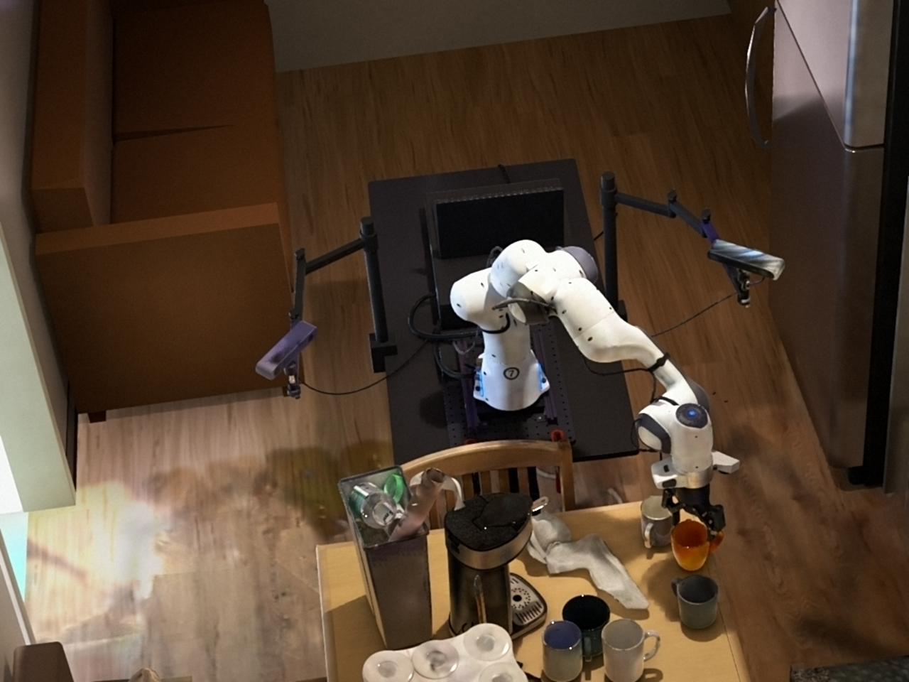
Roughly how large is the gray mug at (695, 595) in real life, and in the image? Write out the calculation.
Real size ≈ 11.8 cm
Edges: (692, 574), (701, 627)
Apparent size = √((701 − 692)² + (627 − 574)²) = 54 px
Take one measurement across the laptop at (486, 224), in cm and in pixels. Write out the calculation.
Real size ≈ 33.2 cm
Edges: (436, 230), (563, 215)
Apparent size = √((563 − 436)² + (230 − 215)²) = 128 px
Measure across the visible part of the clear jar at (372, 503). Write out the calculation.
Real size ≈ 7.8 cm
Edges: (362, 520), (382, 490)
Apparent size = √((382 − 362)² + (520 − 490)²) = 36 px
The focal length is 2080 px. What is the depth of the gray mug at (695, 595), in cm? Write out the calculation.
Distance = focal length × real size / apparent size = 2080 × 11.8 / 54 = 454.5 cm
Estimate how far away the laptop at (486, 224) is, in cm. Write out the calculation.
Distance = focal length × real size / apparent size = 2080 × 33.2 / 128 = 539.5 cm
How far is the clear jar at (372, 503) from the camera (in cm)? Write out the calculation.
Distance = focal length × real size / apparent size = 2080 × 7.8 / 36 = 450.7 cm
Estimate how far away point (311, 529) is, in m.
6.001
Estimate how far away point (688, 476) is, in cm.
448.3
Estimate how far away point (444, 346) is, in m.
5.302
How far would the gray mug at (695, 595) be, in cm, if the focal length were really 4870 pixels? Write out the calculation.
Distance = focal length × real size / apparent size = 4870 × 11.8 / 54 = 1064.2 cm
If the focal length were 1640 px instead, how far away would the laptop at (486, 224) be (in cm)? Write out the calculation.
Distance = focal length × real size / apparent size = 1640 × 33.2 / 128 = 425.4 cm
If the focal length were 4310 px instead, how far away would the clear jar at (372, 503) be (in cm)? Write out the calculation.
Distance = focal length × real size / apparent size = 4310 × 7.8 / 36 = 933.8 cm
